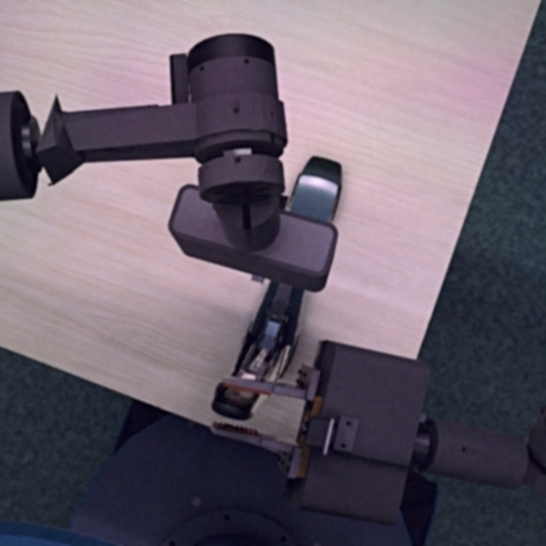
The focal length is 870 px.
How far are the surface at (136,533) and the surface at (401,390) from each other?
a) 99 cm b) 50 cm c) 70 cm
c
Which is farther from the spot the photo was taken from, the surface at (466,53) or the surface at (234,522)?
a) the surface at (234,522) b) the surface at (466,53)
a
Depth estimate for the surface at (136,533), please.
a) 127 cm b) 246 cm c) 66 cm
a
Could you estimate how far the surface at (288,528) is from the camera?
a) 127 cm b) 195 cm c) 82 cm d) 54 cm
a
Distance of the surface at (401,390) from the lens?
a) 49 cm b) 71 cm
b
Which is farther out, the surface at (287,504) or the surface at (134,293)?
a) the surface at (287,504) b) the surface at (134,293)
a
